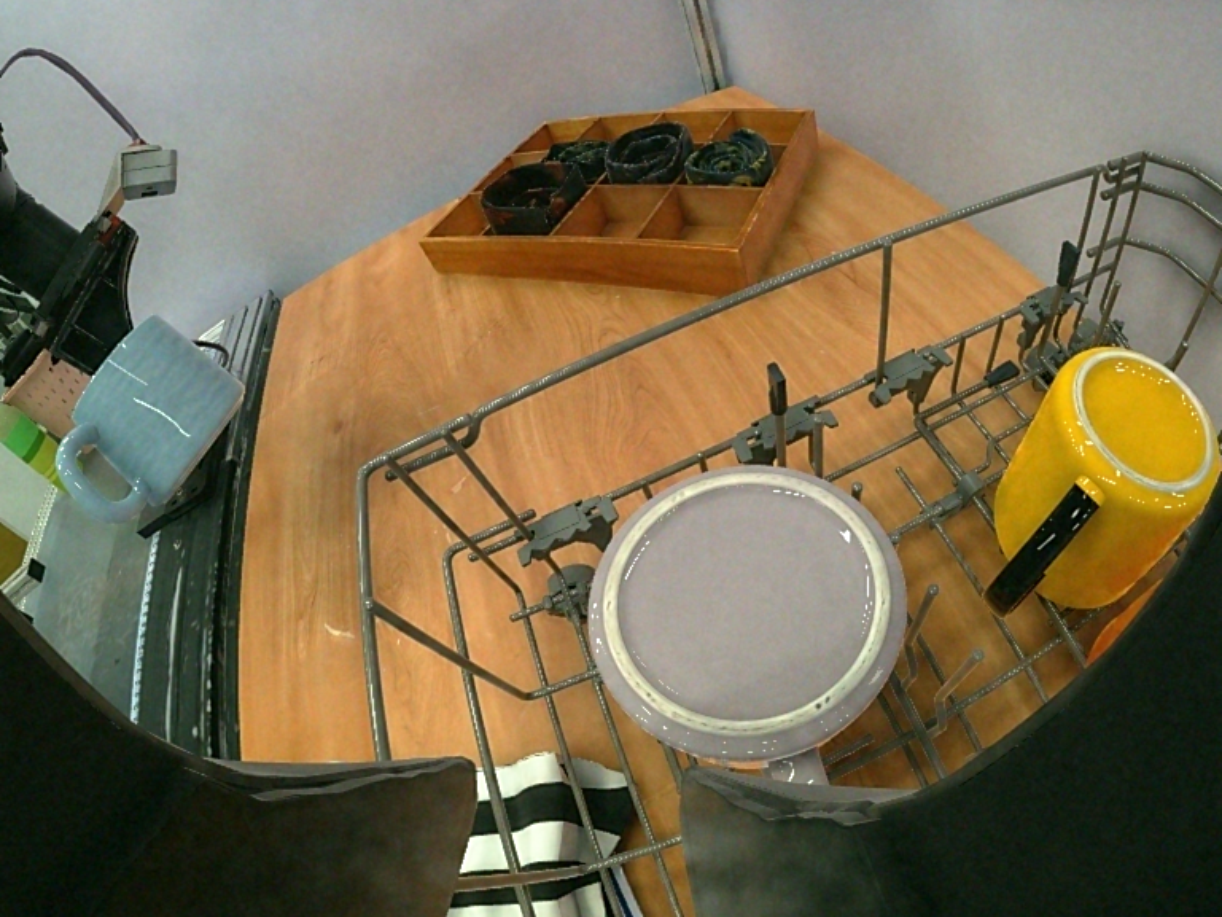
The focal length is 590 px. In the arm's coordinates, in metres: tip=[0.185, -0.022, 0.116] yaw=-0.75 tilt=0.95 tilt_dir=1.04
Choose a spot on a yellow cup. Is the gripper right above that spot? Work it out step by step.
Yellow cup: pixel (1124, 416)
Going straight down, the gripper lands at: (709, 795)
Offset right in the image ≈ 0.188 m
Offset up in the image ≈ 0.096 m
Image right, in the arm's axes = (cos(yaw), sin(yaw)) = (cos(-0.75), sin(-0.75)) = (0.732, -0.682)
Image up, in the arm's axes = (-sin(yaw), cos(yaw)) = (0.682, 0.732)
Move = offset right · image right + offset up · image up = 0.188 · (0.732, -0.682) + 0.096 · (0.682, 0.732) = (0.203, -0.058) m
New position = tip + move = (0.185, -0.022) + (0.203, -0.058) = (0.388, -0.080) m
Distance to move = √(0.203² + (-0.058)²) = 0.211 m
Lined up (within 0.02 m)? 0.211 ≥ 0.02, so no
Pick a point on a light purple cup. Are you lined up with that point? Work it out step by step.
Light purple cup: pixel (783, 616)
Going straight down, the gripper lands at: (709, 795)
Offset right in the image ≈ 0.038 m
Offset up in the image ≈ 0.047 m
Image right, in the arm's axes = (cos(yaw), sin(yaw)) = (cos(-0.75), sin(-0.75)) = (0.732, -0.682)
Image up, in the arm's axes = (-sin(yaw), cos(yaw)) = (0.682, 0.732)
Move = offset right · image right + offset up · image up = 0.038 · (0.732, -0.682) + 0.047 · (0.682, 0.732) = (0.060, 0.008) m
New position = tip + move = (0.185, -0.022) + (0.060, 0.008) = (0.245, -0.014) m
Distance to move = √(0.060² + 0.008²) = 0.061 m
Lined up (within 0.02 m)? 0.061 ≥ 0.02, so no
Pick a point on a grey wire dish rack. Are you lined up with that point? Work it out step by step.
Grey wire dish rack: pixel (1042, 312)
Going straight down, the gripper lands at: (709, 795)
Offset right in the image ≈ 0.217 m
Offset up in the image ≈ 0.202 m
Image right, in the arm's axes = (cos(yaw), sin(yaw)) = (cos(-0.75), sin(-0.75)) = (0.732, -0.682)
Image up, in the arm's axes = (-sin(yaw), cos(yaw)) = (0.682, 0.732)
Move = offset right · image right + offset up · image up = 0.217 · (0.732, -0.682) + 0.202 · (0.682, 0.732) = (0.297, 0.000) m
New position = tip + move = (0.185, -0.022) + (0.297, 0.000) = (0.482, -0.022) m
Distance to move = √(0.297² + 0.000²) = 0.297 m
Lined up (within 0.02 m)? 0.297 ≥ 0.02, so no
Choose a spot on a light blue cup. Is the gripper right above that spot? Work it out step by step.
Light blue cup: pixel (126, 409)
Going straight down, the gripper lands at: (709, 795)
Offset right in the image ≈ -0.288 m
Offset up in the image ≈ 0.164 m
Image right, in the arm's axes = (cos(yaw), sin(yaw)) = (cos(-0.75), sin(-0.75)) = (0.732, -0.682)
Image up, in the arm's axes = (-sin(yaw), cos(yaw)) = (0.682, 0.732)
Move = offset right · image right + offset up · image up = -0.288 · (0.732, -0.682) + 0.164 · (0.682, 0.732) = (-0.099, 0.316) m
New position = tip + move = (0.185, -0.022) + (-0.099, 0.316) = (0.086, 0.294) m
Distance to move = √((-0.099)² + 0.316²) = 0.331 m
Lined up (within 0.02 m)? 0.331 ≥ 0.02, so no
